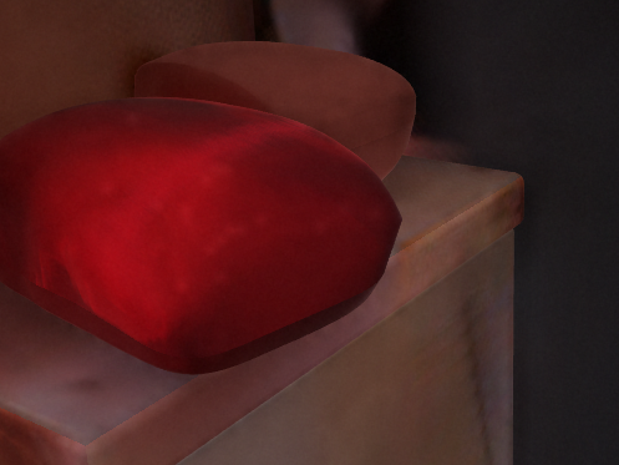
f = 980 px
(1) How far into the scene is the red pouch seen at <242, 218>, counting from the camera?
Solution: About 32.0 centimetres.
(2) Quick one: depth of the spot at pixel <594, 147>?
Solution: Approximately 49.9 centimetres.
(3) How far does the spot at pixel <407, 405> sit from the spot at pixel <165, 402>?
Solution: About 16.8 centimetres apart.
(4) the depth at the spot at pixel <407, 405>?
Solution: 46.3 centimetres.
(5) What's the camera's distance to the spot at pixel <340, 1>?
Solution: Roughly 57.1 centimetres.
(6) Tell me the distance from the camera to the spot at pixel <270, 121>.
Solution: Maybe 39.0 centimetres.
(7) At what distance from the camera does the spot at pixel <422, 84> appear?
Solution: 55.4 centimetres, roughly.
